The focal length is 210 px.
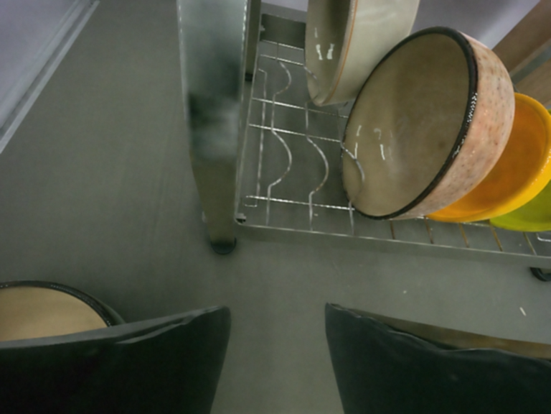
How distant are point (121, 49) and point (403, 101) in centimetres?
37.6

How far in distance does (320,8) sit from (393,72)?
14.4cm

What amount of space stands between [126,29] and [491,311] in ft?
1.98

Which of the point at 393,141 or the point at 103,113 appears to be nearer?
the point at 393,141

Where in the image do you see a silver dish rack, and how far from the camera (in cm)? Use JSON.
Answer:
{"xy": [228, 39], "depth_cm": 6.3}

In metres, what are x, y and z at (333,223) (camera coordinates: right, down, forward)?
(0.065, 0.019, 0.238)

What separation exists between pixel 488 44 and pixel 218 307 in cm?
87.2

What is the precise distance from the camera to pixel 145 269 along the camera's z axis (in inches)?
7.24

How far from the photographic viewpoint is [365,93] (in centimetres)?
19.7

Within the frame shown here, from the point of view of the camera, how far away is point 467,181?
0.12 m

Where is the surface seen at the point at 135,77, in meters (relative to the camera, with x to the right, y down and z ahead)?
(-0.187, -0.172, 0.280)

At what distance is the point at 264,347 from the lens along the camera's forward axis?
0.573ft

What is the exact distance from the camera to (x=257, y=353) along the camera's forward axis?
172 millimetres

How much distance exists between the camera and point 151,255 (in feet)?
0.62

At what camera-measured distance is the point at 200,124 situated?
0.08m

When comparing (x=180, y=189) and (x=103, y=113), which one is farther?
(x=103, y=113)

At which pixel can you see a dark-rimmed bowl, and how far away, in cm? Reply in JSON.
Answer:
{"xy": [458, 129], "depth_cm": 16.1}

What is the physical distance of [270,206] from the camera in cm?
23.3

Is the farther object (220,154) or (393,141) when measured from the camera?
(393,141)
